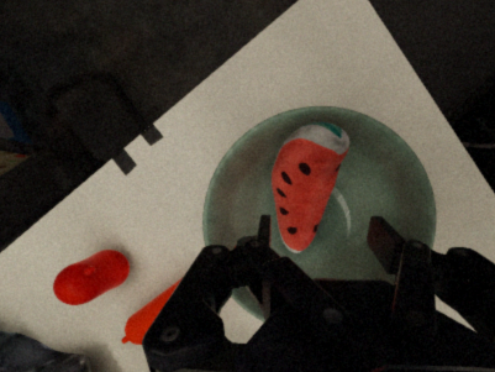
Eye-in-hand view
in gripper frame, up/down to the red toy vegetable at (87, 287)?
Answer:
down by 7.7 cm
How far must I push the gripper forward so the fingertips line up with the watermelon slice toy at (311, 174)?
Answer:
roughly 0.7 cm
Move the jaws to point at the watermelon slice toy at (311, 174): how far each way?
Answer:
left by 0.6 cm; up by 3.3 cm
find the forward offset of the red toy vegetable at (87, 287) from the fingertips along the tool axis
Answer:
roughly 1.9 cm
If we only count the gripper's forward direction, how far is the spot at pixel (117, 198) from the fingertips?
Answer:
roughly 9.5 cm
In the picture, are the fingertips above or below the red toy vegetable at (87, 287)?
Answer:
above
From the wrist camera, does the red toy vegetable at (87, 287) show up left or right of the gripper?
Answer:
left
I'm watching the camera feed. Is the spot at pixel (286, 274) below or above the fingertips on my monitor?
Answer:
below
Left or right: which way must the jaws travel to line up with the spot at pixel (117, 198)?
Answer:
left
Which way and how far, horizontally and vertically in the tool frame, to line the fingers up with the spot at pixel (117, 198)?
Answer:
left by 20.8 cm; down by 1.7 cm
